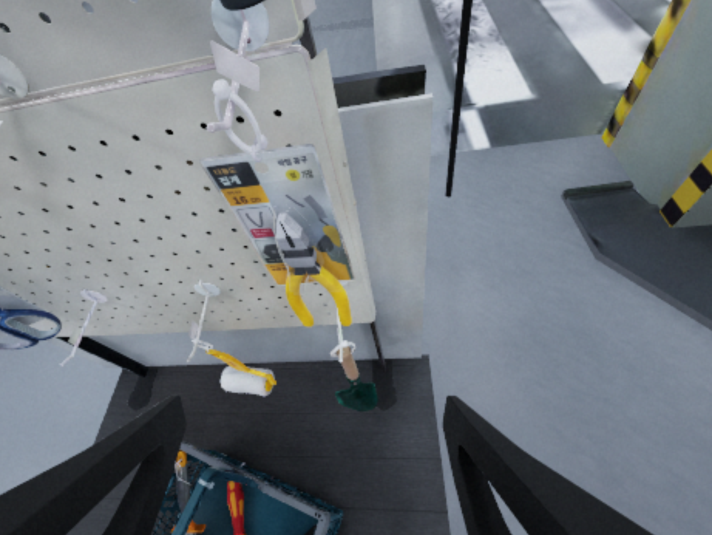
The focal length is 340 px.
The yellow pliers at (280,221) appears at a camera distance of 220 mm.
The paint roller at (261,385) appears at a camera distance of 519 mm.
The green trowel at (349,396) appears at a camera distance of 528 mm.
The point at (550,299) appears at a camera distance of 1699 mm.
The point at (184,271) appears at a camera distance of 413 mm.
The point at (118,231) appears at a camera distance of 348 mm.
